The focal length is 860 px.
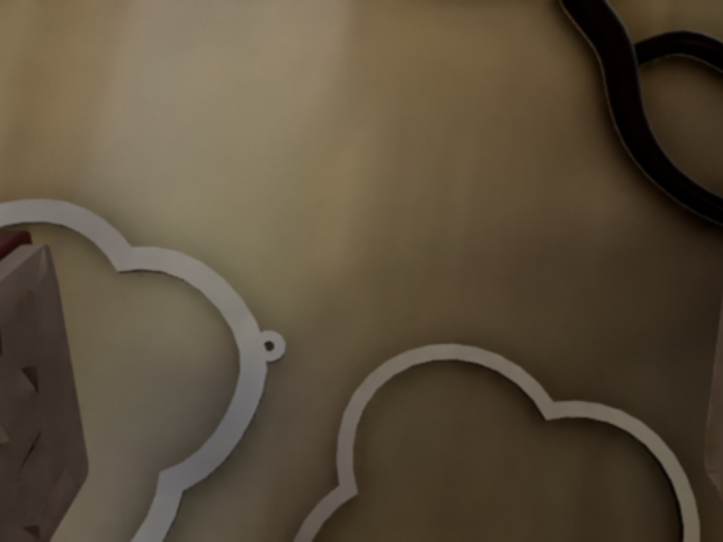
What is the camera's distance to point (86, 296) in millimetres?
182

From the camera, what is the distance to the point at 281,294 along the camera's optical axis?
0.597ft

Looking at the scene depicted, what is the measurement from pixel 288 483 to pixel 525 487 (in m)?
0.048

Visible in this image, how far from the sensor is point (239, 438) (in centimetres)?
17.2

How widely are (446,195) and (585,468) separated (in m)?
0.064

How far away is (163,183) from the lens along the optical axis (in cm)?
18.8

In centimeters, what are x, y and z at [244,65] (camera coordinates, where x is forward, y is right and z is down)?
(19.5, -2.6, -4.7)

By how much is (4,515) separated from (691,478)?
14.8cm

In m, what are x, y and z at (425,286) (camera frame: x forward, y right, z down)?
(0.183, 0.014, 0.003)

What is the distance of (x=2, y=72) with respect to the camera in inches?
7.63

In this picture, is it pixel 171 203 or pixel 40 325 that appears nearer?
pixel 40 325

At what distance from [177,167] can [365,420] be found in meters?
0.069

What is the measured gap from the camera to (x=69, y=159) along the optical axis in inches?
7.44

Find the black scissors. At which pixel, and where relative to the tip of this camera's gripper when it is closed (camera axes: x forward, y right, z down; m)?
(624, 113), offset (0.112, 0.055, -0.041)

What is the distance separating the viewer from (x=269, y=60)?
0.195 meters

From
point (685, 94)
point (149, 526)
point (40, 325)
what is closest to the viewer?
point (40, 325)

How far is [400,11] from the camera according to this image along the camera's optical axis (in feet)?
0.652
